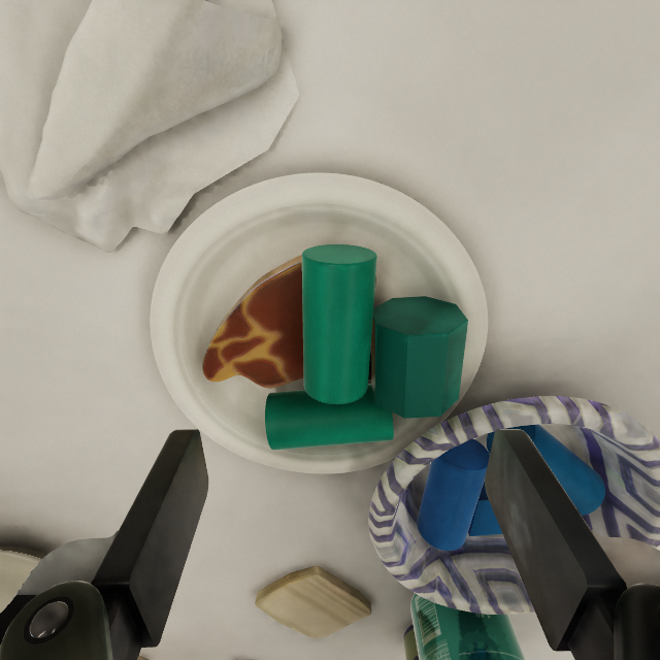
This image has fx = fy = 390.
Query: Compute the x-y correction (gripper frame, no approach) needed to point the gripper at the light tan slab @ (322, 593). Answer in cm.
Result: Aligning the claw with the light tan slab @ (322, 593) in the end effector's frame takes 1.0 cm to the left and 21.8 cm down.
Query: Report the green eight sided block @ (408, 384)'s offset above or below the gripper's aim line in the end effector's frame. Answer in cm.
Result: The TCP, moving up or down in the end effector's frame to center on the green eight sided block @ (408, 384), needs to go 1.4 cm down.
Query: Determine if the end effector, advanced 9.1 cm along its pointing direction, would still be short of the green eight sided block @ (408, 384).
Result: No
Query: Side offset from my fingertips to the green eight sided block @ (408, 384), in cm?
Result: Roughly 2.7 cm to the right for the green eight sided block @ (408, 384).
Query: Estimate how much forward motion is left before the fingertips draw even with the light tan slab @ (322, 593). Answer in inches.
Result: Around 3.2 in forward.
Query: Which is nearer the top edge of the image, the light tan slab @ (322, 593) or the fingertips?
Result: The fingertips are nearer the top of the image than the light tan slab @ (322, 593).
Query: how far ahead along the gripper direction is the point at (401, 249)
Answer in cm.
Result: Something like 8.0 cm.
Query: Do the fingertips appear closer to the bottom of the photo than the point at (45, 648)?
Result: No.
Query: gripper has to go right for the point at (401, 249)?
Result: Yes
